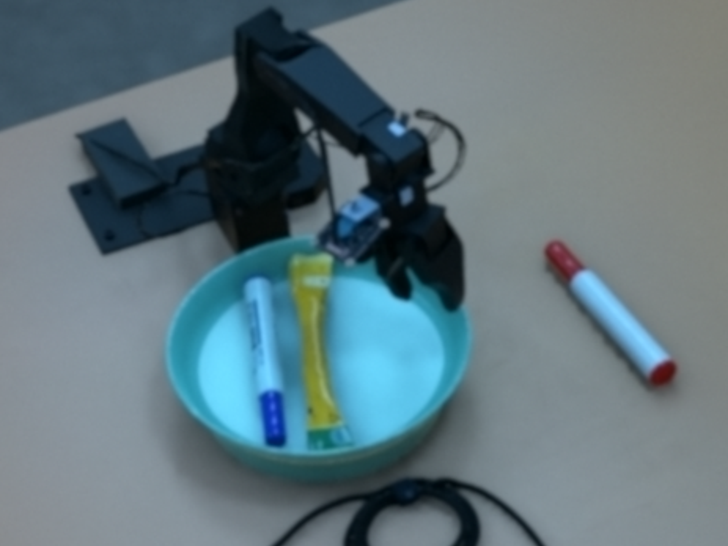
The blue-capped white marker at (263, 285) appears at a camera distance of one hundred eighty-eight centimetres.
The red-capped white marker at (662, 365) appears at a camera distance of one hundred eighty-four centimetres.
The yellow packet at (323, 431) appears at a camera distance of one hundred seventy-nine centimetres.
Pixel (260, 142) appears at a camera distance of one hundred eighty-nine centimetres.
